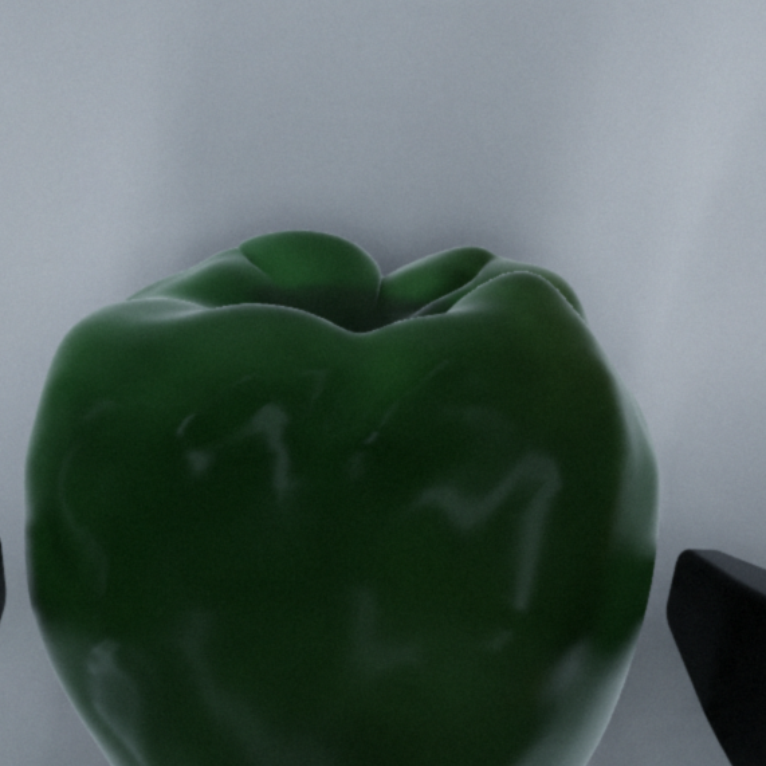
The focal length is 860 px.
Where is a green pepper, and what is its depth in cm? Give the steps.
Location: (415, 682)
Edge pixels: (65, 695), (645, 420)
Apparent size = √((645 − 65)² + (695 − 420)²) = 642 px
Real size ≈ 6.7 cm
Distance from the camera = focal length × real size / apparent size = 860 × 6.7 / 642 = 9.0 cm
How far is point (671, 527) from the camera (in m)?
0.145
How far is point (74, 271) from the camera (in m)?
0.163
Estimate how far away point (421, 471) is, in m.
0.079
